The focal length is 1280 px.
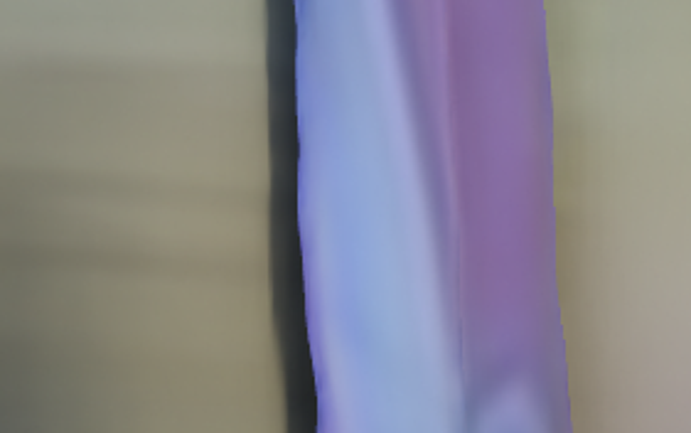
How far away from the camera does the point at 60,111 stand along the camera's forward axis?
222 millimetres

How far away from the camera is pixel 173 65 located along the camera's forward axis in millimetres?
223

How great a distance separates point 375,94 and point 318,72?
0.012 metres

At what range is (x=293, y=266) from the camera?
0.216 metres

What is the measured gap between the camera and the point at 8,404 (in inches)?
8.33

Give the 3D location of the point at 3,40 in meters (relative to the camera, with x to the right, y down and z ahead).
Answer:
(-0.059, -0.030, 0.224)

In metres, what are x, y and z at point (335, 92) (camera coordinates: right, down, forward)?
(-0.001, -0.018, 0.186)

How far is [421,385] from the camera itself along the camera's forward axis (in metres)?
0.174

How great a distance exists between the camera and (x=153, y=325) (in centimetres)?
21.4

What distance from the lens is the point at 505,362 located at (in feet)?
0.591

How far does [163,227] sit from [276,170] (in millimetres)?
21

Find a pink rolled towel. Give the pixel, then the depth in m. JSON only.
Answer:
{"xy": [392, 33], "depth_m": 0.182}

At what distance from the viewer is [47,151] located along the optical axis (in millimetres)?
220

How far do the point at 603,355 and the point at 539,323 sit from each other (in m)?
0.031
